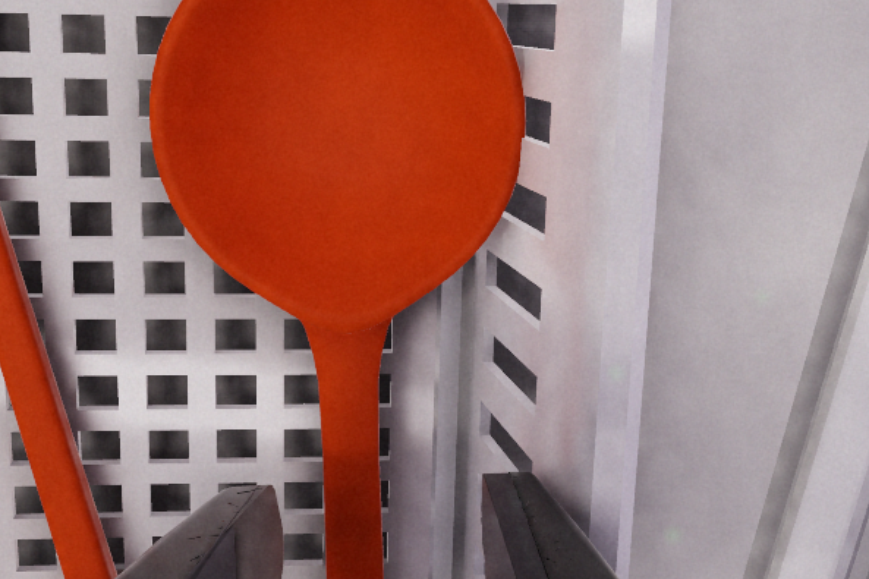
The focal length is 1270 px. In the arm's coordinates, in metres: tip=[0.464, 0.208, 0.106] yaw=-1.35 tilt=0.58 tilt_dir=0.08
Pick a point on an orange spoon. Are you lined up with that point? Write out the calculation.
Orange spoon: at (292, 82)
Where the gripper would land: (364, 398)
Gap right in the picture ≈ -0.007 m
Gap up in the picture ≈ 0.038 m
Picture right, in the arm's axes = (cos(yaw), sin(yaw)) = (cos(-1.35), sin(-1.35)) = (0.219, -0.976)
Picture up, in the arm's axes = (-sin(yaw), cos(yaw)) = (0.976, 0.219)
Move = gap right × picture right + gap up × picture up = -0.007 × (0.219, -0.976) + 0.038 × (0.976, 0.219) = (0.036, 0.015) m
Goal = tip + move = (0.464, 0.208) + (0.036, 0.015) = (0.500, 0.223) m
Distance to move = √(0.036² + 0.015²) = 0.039 m
Lined up (within 0.02 m)? 0.039 ≥ 0.02, so no
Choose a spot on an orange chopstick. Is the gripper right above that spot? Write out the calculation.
Orange chopstick: at (27, 367)
Where the gripper would land: (364, 398)
Gap right in the picture ≈ -0.040 m
Gap up in the picture ≈ 0.006 m
Picture right, in the arm's axes = (cos(yaw), sin(yaw)) = (cos(-1.35), sin(-1.35)) = (0.219, -0.976)
Picture up, in the arm's axes = (-sin(yaw), cos(yaw)) = (0.976, 0.219)
Move = gap right × picture right + gap up × picture up = -0.040 × (0.219, -0.976) + 0.006 × (0.976, 0.219) = (-0.003, 0.040) m
Goal = tip + move = (0.464, 0.208) + (-0.003, 0.040) = (0.461, 0.248) m
Distance to move = √((-0.003)² + 0.040²) = 0.040 m
Lined up (within 0.02 m)? 0.040 ≥ 0.02, so no
